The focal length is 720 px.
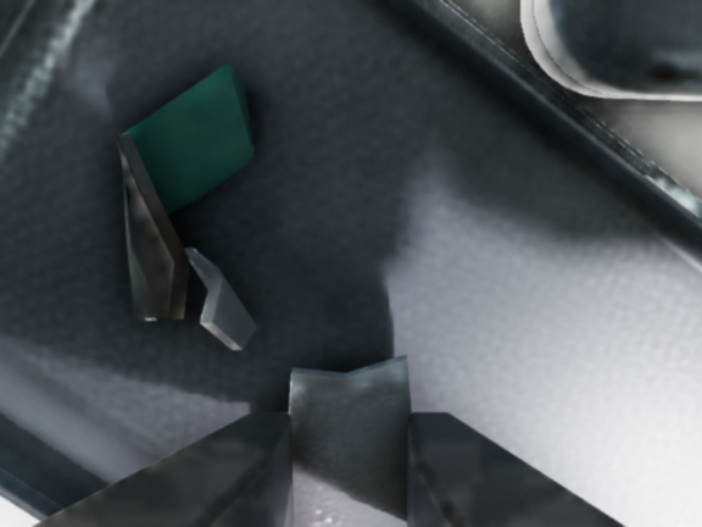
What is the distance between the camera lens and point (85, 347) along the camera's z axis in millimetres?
84

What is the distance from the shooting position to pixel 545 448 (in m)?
0.083

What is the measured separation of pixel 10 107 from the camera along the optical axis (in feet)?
0.258

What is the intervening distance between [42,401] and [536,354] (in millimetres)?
57

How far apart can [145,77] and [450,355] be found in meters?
0.045

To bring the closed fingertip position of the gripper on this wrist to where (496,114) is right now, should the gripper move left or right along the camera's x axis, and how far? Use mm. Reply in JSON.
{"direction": "right", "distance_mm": 17}

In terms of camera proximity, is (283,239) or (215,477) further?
(283,239)

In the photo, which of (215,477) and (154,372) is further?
(154,372)

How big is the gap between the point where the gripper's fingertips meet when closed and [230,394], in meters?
0.017

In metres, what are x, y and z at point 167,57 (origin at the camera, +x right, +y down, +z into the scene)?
(-0.019, -0.021, 0.077)

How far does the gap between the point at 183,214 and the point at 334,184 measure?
17mm

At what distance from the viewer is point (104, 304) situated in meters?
0.083

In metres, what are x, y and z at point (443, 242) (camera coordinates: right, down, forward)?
(0.010, -0.002, 0.079)

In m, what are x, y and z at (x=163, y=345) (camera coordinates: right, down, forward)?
(-0.021, 0.009, 0.083)

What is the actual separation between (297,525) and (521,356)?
0.030 metres

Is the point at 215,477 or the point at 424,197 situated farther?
the point at 424,197

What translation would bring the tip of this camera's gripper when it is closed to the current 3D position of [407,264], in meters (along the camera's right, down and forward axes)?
(0.007, -0.020, 0.006)

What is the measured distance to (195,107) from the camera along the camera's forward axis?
0.233 ft

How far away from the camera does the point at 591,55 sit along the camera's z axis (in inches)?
2.27

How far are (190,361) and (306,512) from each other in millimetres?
22

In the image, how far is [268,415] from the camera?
0.069 metres

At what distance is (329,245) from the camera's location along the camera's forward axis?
0.080 metres

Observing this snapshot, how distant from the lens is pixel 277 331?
0.270 feet

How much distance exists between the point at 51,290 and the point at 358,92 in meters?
0.041
